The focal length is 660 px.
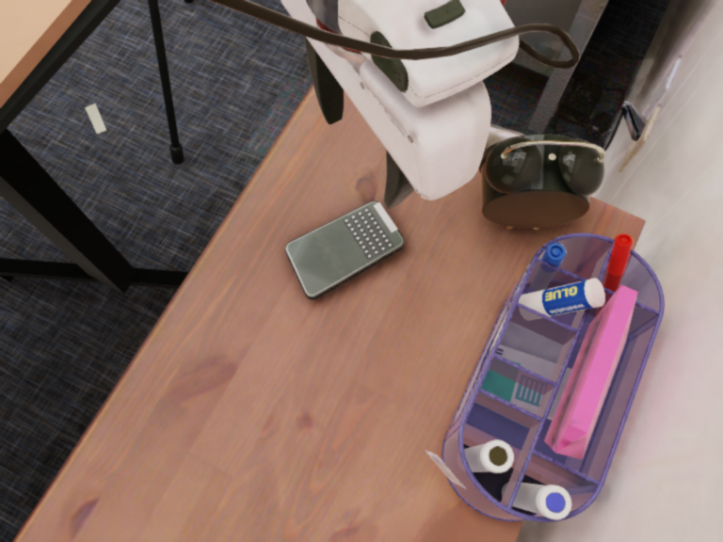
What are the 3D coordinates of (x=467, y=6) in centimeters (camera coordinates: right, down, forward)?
(5.3, -13.3, 33.2)

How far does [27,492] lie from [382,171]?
1.026 metres

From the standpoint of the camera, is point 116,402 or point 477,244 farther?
point 477,244

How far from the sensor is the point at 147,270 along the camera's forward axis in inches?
52.23

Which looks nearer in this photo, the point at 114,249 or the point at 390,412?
the point at 390,412

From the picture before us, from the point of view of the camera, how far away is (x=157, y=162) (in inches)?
59.08

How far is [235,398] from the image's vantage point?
57.1 centimetres

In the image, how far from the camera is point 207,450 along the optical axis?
1.822ft

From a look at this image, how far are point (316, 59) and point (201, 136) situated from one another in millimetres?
1116

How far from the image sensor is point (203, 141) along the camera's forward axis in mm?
1520

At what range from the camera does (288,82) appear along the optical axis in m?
1.577

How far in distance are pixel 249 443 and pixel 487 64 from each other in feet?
1.219

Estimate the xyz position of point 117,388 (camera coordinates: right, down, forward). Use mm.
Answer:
(-213, 102, 574)

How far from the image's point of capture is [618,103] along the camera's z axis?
155.4 centimetres

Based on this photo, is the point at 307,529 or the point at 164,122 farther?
the point at 164,122

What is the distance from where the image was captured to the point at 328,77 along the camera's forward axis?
0.497m

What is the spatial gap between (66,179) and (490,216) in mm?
1194
